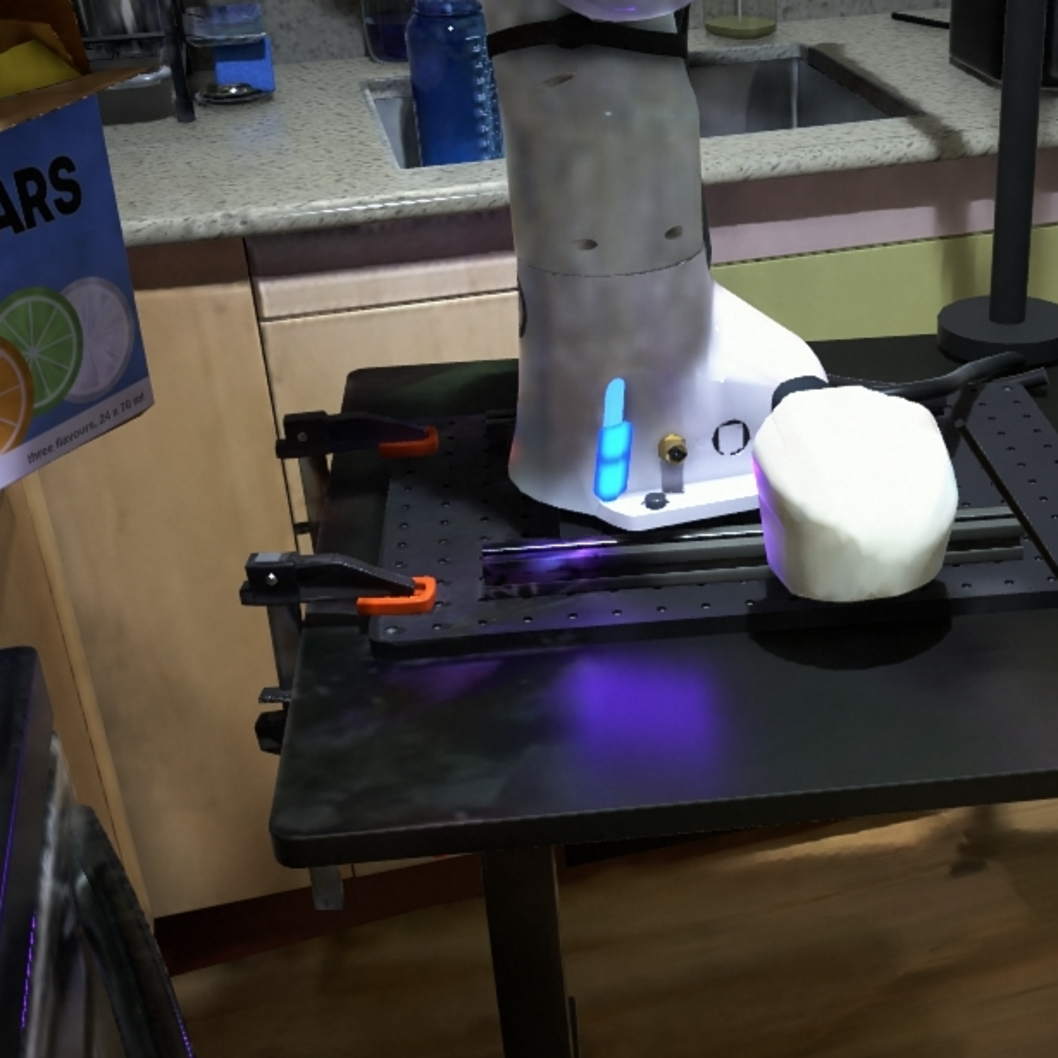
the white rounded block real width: 4.2 inches
